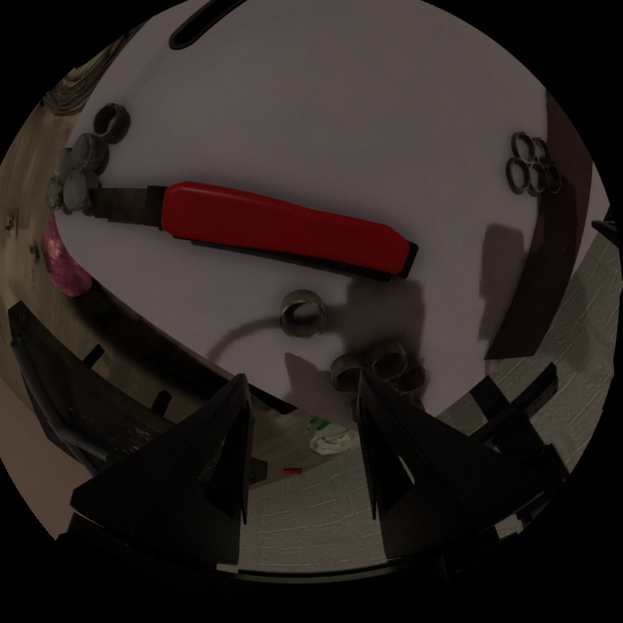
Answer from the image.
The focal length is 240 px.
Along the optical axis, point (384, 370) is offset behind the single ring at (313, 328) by 25 millimetres.
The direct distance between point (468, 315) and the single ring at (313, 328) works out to 117 millimetres.
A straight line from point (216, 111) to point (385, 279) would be 125 millimetres long.
